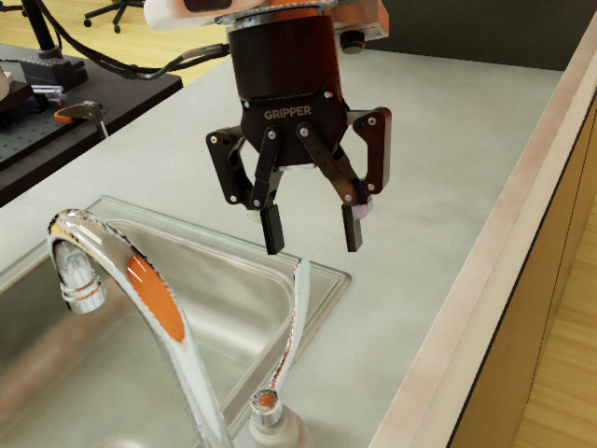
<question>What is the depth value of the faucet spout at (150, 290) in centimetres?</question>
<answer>24.4</answer>
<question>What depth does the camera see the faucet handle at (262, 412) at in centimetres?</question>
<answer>36.9</answer>
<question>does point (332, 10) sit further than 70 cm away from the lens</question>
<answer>No</answer>
